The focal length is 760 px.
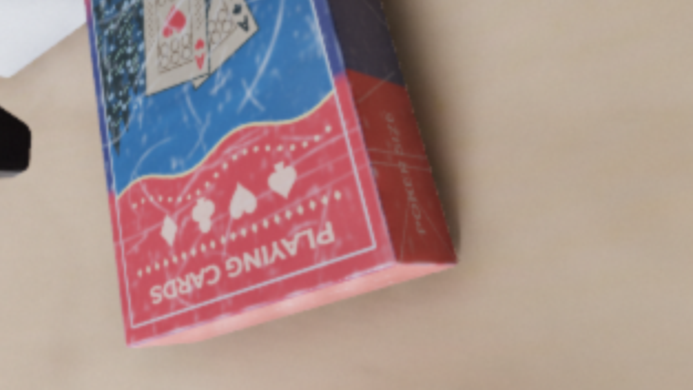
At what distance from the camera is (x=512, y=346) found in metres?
0.118

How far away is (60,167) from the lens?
18.7 centimetres

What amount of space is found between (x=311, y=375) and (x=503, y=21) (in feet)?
0.223

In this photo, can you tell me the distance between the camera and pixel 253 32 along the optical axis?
0.413 ft

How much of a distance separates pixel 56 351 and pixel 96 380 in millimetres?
17

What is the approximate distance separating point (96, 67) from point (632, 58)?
0.099 m

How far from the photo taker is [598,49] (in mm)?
113

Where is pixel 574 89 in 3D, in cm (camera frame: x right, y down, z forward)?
(3.2, -1.6, 11.5)

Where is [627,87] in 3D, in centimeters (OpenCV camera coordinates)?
(3.8, -1.5, 11.1)

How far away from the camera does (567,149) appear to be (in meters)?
0.115

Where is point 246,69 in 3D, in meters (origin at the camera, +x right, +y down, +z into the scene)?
(-0.017, -0.021, 0.126)

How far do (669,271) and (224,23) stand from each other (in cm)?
7.7

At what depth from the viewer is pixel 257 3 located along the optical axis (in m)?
0.126

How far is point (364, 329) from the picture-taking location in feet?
0.436

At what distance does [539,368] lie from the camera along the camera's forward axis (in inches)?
4.57

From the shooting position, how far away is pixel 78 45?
187 mm
